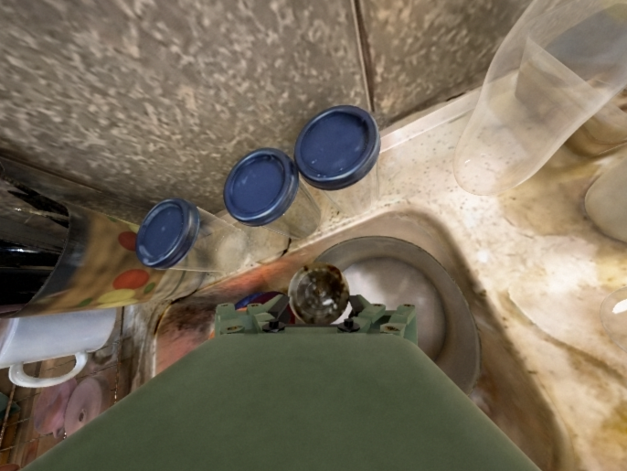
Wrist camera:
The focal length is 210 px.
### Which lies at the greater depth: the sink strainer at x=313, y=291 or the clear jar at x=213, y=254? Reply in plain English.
Looks like the clear jar.

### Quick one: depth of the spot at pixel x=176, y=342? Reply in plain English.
That's 0.379 m.

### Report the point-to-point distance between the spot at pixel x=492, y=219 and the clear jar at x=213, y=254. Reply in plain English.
Just about 0.328 m.

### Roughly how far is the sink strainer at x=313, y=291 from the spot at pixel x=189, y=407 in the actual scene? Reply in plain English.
Close to 0.158 m.

